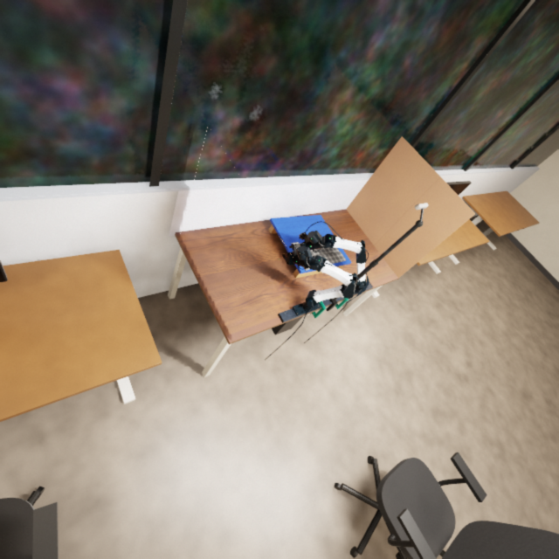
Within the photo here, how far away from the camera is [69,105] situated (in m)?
1.223

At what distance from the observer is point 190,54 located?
1290mm

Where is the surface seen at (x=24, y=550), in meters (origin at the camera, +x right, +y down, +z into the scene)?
(-0.981, 1.041, 1.233)

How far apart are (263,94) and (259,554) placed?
2.577 metres

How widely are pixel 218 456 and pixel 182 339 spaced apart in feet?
2.815

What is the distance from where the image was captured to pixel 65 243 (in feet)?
5.546

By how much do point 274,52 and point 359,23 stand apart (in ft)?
1.530

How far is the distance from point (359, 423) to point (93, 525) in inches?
75.26

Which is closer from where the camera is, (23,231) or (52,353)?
(52,353)

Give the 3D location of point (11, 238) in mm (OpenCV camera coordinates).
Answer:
(-1254, -194, 1505)

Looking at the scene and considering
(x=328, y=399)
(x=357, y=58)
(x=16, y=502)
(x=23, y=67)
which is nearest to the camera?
(x=23, y=67)

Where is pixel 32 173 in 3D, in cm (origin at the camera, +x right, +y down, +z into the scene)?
(-104.9, -45.1, 136.6)

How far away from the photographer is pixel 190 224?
2.084 m

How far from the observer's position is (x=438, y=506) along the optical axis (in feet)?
6.599

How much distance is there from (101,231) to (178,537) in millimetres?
1760

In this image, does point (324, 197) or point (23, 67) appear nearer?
point (23, 67)

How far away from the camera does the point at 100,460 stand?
1.856 meters

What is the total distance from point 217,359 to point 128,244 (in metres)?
0.904

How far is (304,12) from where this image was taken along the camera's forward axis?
1.378m

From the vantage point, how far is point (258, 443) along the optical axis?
2.254 meters

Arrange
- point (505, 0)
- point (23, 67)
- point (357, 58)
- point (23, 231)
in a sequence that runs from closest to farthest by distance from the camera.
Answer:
1. point (23, 67)
2. point (23, 231)
3. point (357, 58)
4. point (505, 0)

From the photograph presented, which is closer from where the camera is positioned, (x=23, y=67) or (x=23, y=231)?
(x=23, y=67)

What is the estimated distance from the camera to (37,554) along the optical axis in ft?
3.605
